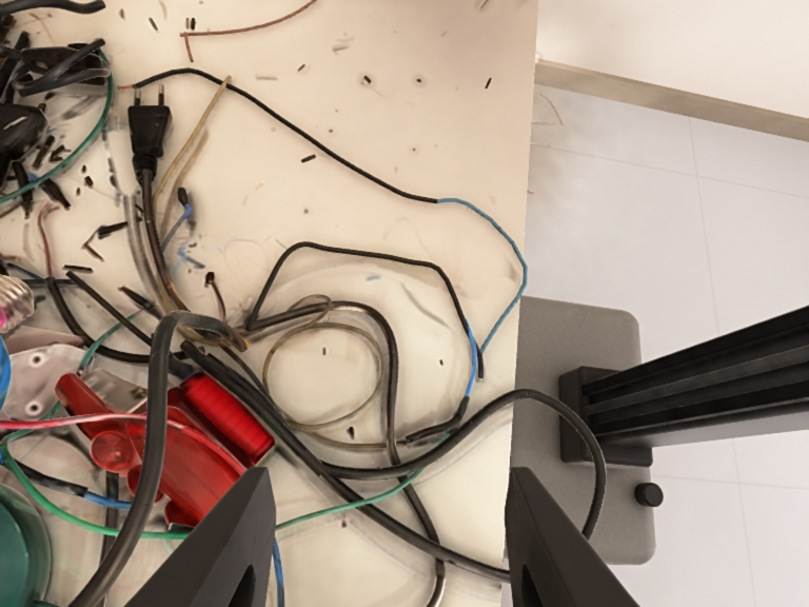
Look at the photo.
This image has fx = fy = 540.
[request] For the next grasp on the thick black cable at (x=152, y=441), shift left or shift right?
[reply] Going by the photo, left.
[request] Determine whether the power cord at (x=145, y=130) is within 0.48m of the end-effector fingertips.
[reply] Yes.
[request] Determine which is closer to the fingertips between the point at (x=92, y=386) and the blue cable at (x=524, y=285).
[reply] The closer one is the point at (x=92, y=386).
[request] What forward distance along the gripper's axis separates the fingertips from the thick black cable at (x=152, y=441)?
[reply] Looks like 0.063m.
